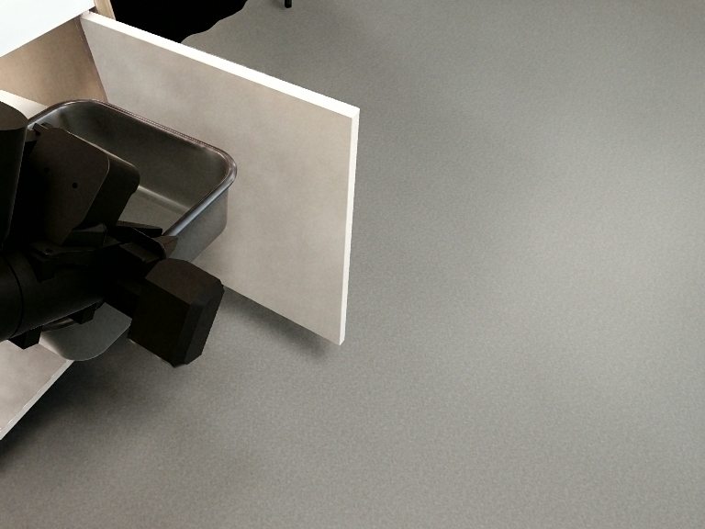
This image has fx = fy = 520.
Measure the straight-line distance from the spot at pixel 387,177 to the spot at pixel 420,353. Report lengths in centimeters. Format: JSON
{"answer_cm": 43.8}
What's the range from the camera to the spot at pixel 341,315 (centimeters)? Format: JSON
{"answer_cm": 64.8}
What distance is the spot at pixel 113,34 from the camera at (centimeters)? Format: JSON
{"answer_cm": 51.2}
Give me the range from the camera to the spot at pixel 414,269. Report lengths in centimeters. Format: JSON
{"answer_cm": 97.4}
